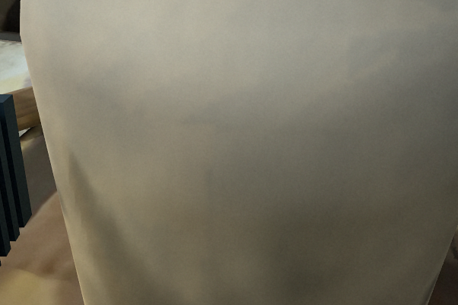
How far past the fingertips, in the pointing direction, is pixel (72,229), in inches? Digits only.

0.6

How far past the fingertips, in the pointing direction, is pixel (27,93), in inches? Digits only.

7.5

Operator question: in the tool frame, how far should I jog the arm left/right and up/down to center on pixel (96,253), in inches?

left 1.4 and down 1.0

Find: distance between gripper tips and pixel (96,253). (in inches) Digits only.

1.7

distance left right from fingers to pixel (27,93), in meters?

left 0.120

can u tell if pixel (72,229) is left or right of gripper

left

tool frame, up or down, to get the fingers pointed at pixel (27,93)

down

